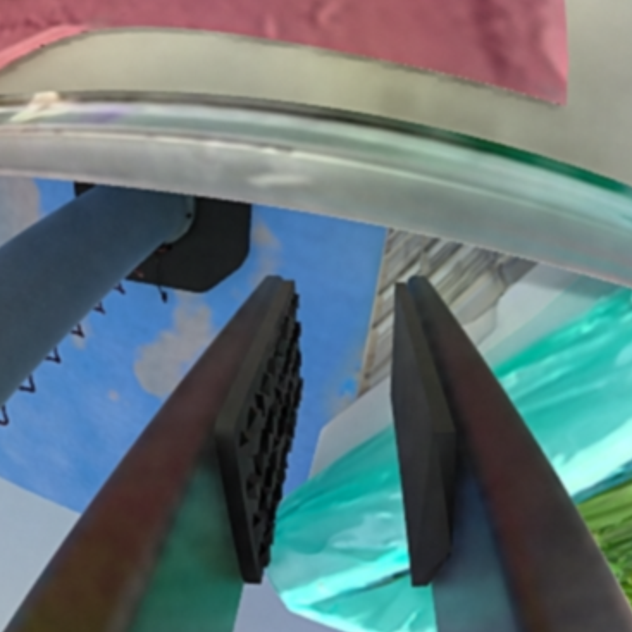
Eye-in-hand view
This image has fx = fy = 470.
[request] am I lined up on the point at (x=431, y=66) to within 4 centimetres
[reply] No.
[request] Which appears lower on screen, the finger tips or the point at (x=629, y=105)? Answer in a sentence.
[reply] In the picture, the finger tips appear lower than the point at (x=629, y=105).
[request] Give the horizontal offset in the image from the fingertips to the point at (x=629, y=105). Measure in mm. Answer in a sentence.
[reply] The lateral move that lines the hand up with the point at (x=629, y=105) is 77 millimetres to the right.
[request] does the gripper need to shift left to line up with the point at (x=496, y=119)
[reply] No.
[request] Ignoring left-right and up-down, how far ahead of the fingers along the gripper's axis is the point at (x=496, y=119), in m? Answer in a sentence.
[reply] The fingertips would draw even with the point at (x=496, y=119) after a forward move of 0.041 metres.
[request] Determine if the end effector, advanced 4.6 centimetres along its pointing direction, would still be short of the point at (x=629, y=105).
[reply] No.
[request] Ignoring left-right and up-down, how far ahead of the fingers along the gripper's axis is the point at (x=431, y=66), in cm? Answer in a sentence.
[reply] In the pointing direction, the distance still to close between the jaws and the point at (x=431, y=66) is 3.6 centimetres.
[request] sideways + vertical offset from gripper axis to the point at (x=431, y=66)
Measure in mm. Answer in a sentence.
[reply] Move the gripper 20 millimetres to the right and 59 millimetres up.
